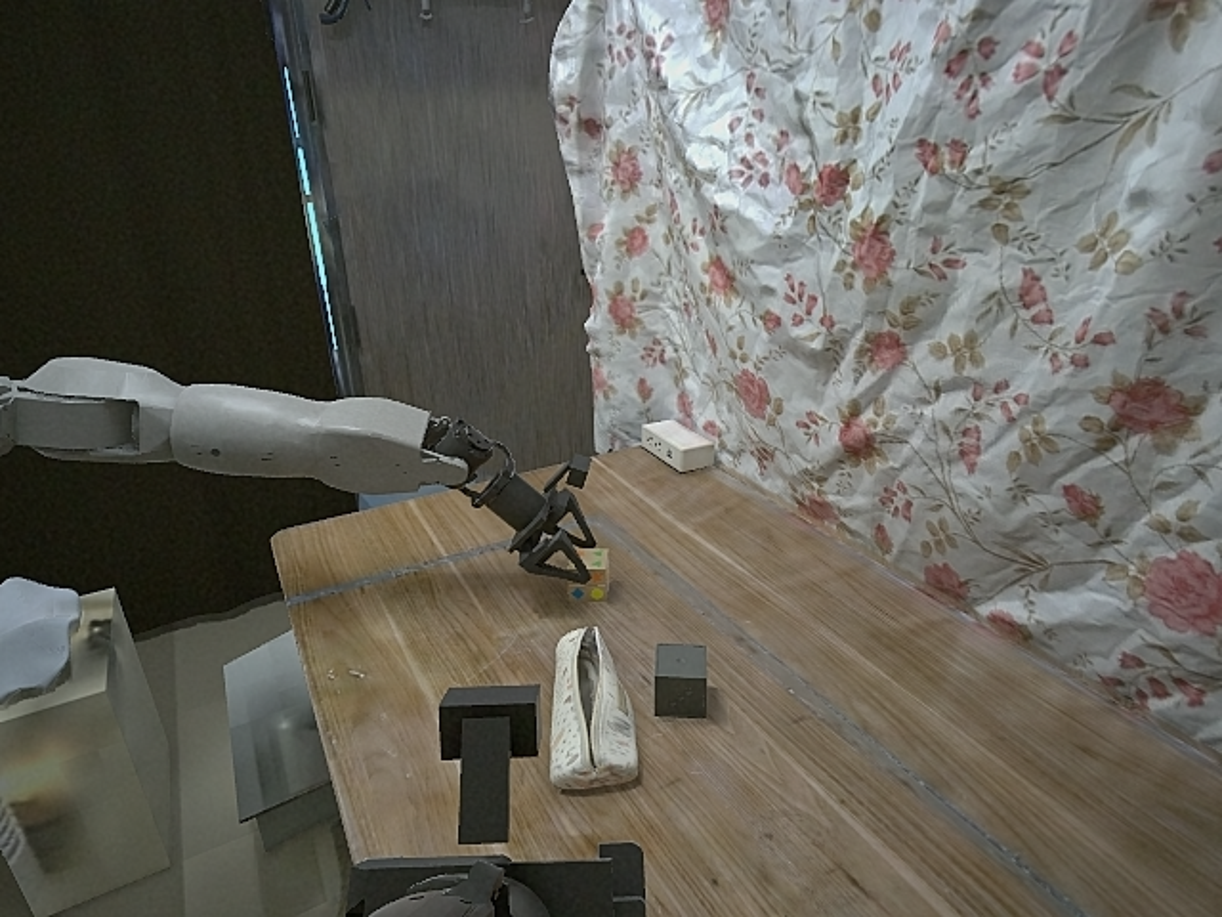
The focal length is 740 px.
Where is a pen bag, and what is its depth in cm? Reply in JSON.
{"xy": [592, 692], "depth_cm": 80.6}
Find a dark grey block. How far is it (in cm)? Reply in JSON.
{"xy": [686, 702], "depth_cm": 76.2}
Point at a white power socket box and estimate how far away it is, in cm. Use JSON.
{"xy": [676, 447], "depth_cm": 130.4}
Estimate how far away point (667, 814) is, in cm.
66.2
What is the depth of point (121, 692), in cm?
151.9
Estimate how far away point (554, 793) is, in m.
0.685
